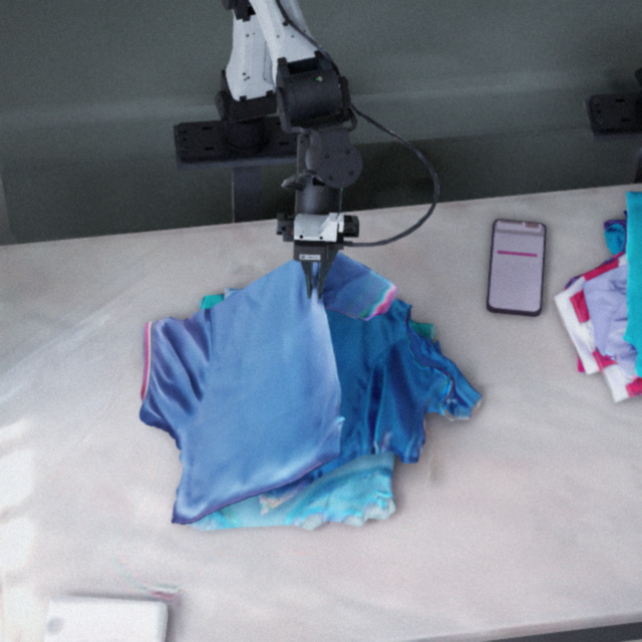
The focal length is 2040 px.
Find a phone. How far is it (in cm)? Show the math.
Location: (515, 258)
Opposite edges: (489, 265), (543, 269)
Apparent size = sqrt((543 - 489)**2 + (269 - 265)**2) = 54 px
True size ~ 7.6 cm
Depth = focal length * true size / apparent size = 2040 * 7.6 / 54 = 287.1 cm
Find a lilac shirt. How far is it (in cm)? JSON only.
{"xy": [613, 292], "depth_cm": 282.1}
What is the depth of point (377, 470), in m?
2.66
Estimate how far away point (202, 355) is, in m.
2.75
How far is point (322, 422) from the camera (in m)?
2.52
